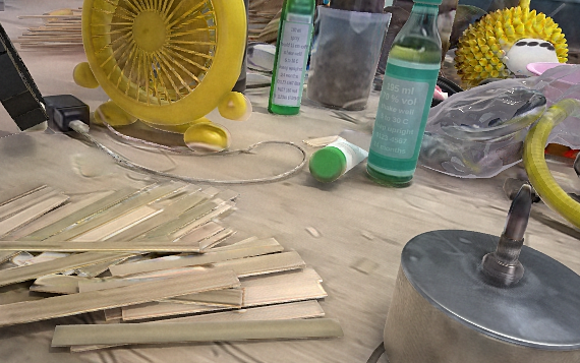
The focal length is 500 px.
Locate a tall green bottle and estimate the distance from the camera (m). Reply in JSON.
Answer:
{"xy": [421, 59], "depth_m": 0.462}

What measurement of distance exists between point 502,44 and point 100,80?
688 mm

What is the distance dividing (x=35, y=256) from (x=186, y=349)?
0.13m

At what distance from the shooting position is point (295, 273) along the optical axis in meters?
0.35

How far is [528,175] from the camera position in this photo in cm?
49.4

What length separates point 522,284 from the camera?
265 millimetres

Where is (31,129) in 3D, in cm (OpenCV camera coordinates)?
(-24.7, -4.9, 45.9)

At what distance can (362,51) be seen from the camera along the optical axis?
708mm

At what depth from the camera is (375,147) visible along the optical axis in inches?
20.10

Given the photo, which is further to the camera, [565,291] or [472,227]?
[472,227]

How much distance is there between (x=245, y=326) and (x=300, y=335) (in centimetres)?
3.2

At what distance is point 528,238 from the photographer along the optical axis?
0.44m

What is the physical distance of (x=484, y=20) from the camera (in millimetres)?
939

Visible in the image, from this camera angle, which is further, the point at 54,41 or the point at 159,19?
the point at 54,41

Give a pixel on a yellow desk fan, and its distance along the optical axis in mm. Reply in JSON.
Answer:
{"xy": [145, 2], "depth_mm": 519}

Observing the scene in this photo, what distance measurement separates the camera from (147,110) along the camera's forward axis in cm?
54.0

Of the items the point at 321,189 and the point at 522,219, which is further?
the point at 321,189

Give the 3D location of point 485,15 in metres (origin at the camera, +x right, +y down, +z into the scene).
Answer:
(0.369, -0.314, 0.955)

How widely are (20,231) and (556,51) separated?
2.954 ft

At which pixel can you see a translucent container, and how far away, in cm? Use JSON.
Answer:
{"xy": [350, 53], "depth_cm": 70.7}
